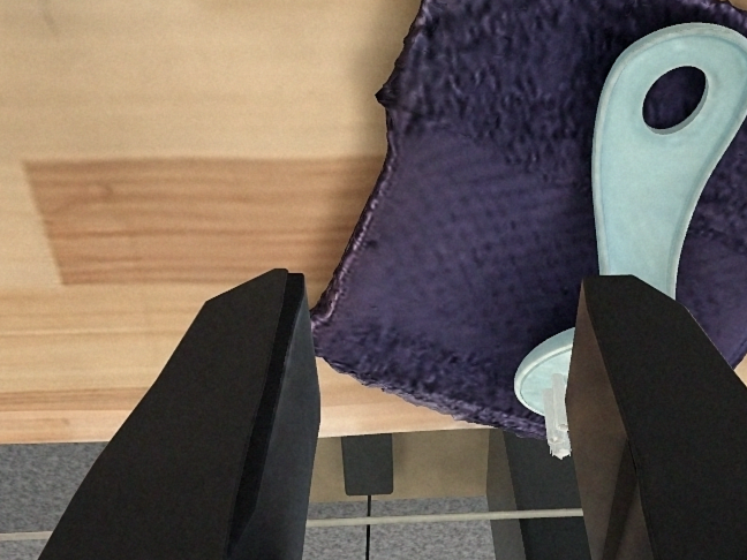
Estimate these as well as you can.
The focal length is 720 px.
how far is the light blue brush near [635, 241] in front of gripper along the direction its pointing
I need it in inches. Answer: 2.0 in.
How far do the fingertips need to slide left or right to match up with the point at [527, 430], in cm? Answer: Right 2.1 cm.
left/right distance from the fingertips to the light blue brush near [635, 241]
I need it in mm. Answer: Right 38 mm.
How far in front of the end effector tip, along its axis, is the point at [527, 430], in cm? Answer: 5.0 cm.
